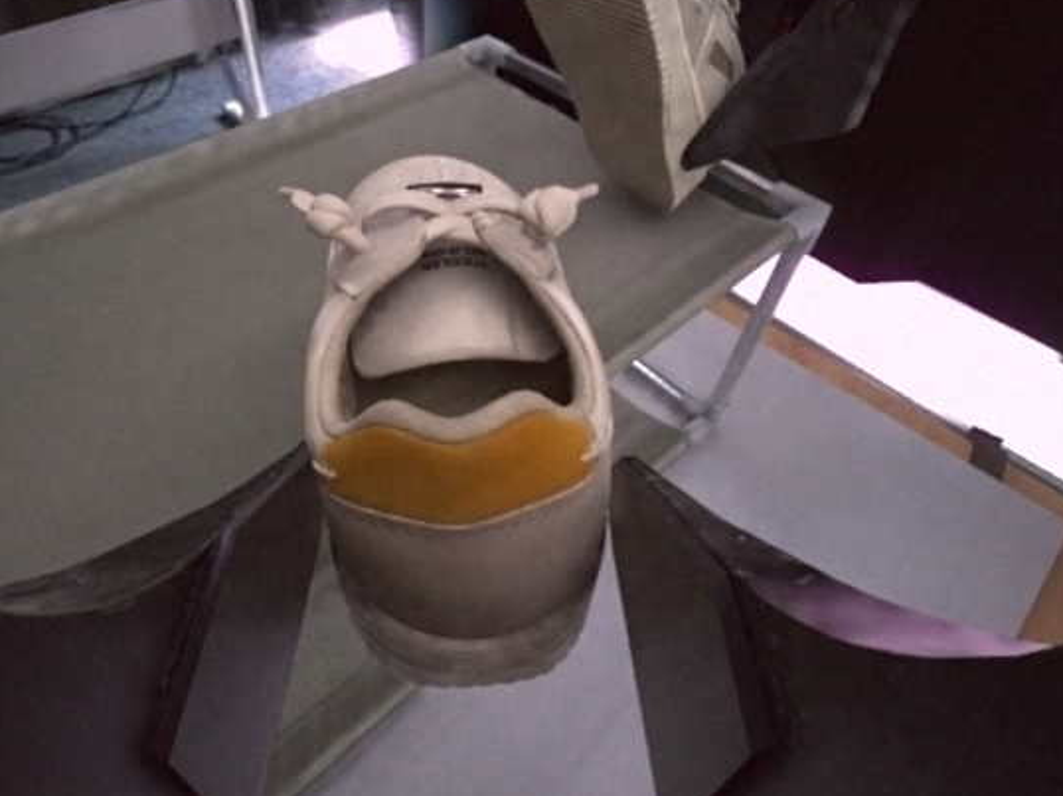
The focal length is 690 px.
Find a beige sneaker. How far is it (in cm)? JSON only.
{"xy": [475, 297], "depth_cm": 15.3}
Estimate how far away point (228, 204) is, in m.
0.36
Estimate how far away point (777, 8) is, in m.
0.33
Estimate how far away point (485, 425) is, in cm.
10.4
